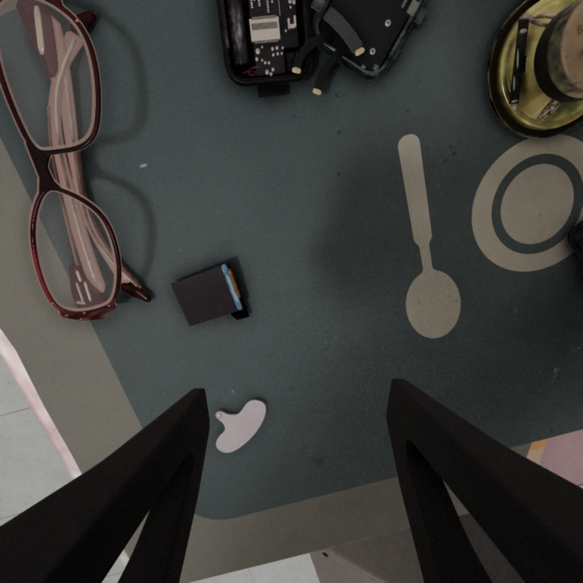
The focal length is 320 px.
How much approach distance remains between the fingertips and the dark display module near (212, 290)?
8.3 centimeters.
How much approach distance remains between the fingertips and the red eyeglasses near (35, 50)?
8.5 centimeters.
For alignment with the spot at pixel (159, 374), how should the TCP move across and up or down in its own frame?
Left: 7.8 centimeters / down: 5.7 centimeters.
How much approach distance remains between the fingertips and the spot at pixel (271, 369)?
8.2 centimeters.
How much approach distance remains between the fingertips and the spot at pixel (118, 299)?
8.6 centimeters.
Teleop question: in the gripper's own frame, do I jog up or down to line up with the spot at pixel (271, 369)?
Down.
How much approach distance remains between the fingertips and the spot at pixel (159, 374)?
7.9 centimeters.
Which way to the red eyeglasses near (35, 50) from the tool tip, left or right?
Left.
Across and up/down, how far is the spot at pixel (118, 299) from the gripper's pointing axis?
Left: 9.4 centimeters / down: 1.2 centimeters.
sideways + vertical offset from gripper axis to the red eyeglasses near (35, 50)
Left: 10.0 centimeters / up: 9.5 centimeters.
